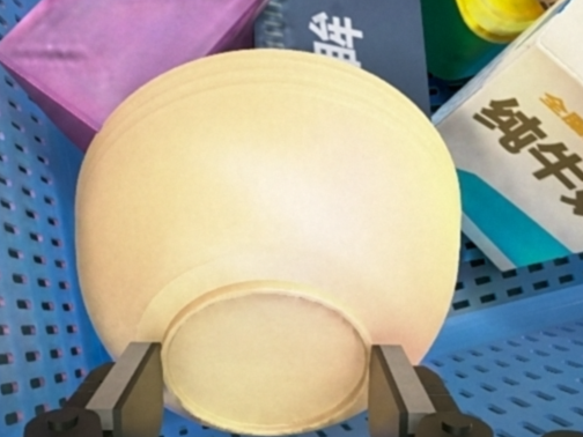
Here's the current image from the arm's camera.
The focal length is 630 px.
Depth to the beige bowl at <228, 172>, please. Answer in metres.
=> 0.139 meters
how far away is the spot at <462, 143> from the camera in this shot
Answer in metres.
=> 0.208 meters
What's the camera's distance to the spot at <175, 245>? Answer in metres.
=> 0.139 meters
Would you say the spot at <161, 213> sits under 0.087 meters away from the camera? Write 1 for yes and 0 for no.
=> 0
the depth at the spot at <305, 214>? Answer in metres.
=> 0.137 meters
